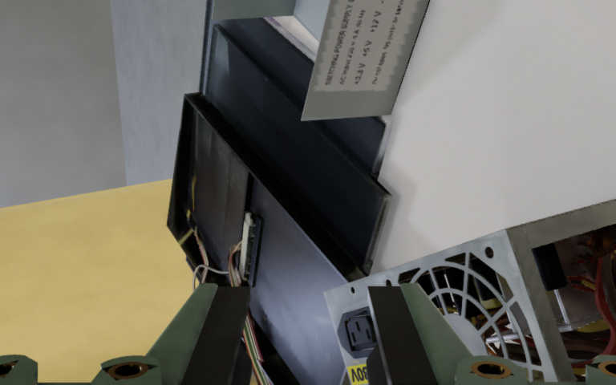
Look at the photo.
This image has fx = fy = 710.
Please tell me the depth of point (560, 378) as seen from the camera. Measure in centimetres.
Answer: 25.7 cm
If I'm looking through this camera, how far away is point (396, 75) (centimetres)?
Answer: 50.9 cm
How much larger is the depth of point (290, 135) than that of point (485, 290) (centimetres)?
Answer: 31.6 cm
